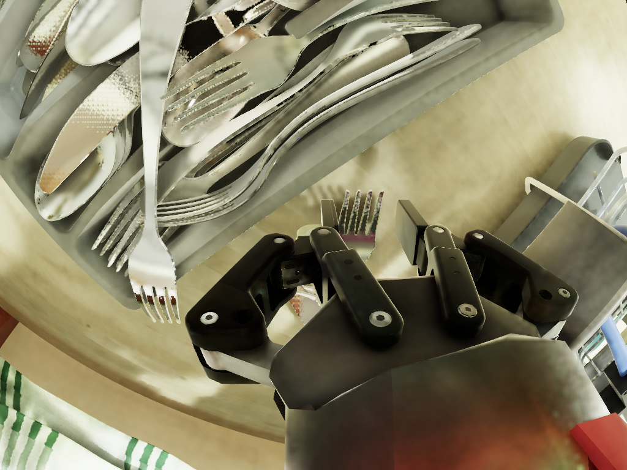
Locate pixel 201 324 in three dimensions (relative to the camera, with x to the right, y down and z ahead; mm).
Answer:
(-31, 25, 79)

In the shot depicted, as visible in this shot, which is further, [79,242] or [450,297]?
[79,242]

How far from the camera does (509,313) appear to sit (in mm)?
81

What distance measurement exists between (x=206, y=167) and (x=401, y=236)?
0.113 m

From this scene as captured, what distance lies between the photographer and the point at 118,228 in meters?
0.155

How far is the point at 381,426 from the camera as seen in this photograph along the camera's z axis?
3.7cm

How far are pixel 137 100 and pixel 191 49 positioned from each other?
0.114 feet

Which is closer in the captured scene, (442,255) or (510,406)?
(510,406)

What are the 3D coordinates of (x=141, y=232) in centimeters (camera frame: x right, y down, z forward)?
(-10.4, -0.2, 16.3)

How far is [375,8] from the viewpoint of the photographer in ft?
0.379

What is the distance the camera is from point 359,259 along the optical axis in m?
0.100

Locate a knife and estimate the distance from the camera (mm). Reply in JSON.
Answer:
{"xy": [128, 95], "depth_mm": 113}

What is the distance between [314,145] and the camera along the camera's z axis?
0.478ft

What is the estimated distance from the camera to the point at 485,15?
0.129 m

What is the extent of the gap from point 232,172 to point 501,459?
173 mm

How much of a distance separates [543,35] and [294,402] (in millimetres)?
188

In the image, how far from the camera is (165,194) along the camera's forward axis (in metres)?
0.138

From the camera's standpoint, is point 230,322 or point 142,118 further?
point 142,118

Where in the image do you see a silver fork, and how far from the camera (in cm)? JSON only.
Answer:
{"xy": [146, 265], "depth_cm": 14.0}
